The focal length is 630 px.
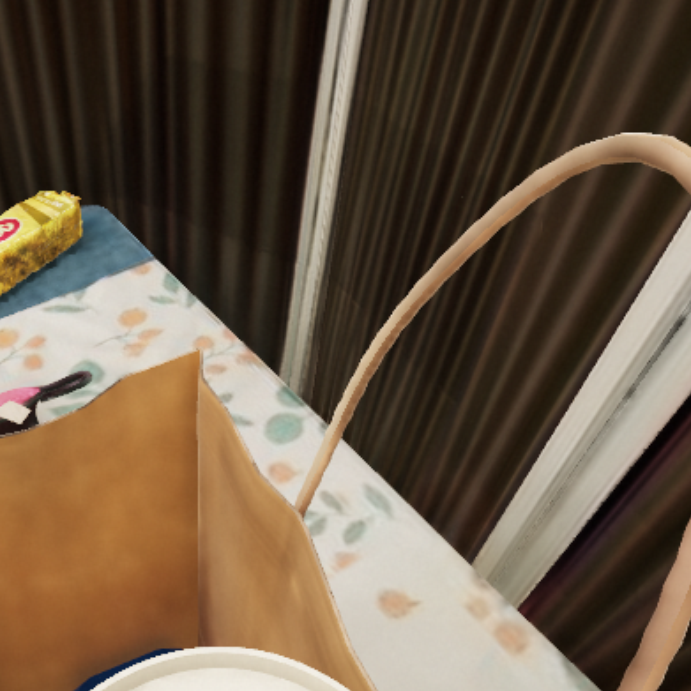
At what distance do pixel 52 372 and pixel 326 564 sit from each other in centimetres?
28.9

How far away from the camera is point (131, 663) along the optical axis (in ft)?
0.973

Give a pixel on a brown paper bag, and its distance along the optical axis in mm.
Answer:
[154, 490], 239 mm

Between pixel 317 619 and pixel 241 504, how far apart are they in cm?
4.6

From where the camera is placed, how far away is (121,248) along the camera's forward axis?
0.675 metres

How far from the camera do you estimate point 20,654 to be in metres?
0.257

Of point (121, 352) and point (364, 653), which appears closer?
point (364, 653)

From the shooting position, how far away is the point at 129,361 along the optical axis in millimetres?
541

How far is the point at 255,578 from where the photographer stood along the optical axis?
0.643ft

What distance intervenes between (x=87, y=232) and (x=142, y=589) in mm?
524

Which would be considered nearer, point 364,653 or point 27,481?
point 27,481

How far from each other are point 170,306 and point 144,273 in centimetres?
6.5

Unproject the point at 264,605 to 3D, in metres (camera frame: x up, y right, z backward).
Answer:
(-0.083, -0.027, -0.196)

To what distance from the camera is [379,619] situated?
15.86 inches

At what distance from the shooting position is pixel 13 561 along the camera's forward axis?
0.683 feet

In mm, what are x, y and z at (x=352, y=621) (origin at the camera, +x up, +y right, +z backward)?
(-175, 1, -398)

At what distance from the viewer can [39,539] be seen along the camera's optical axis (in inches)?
8.16
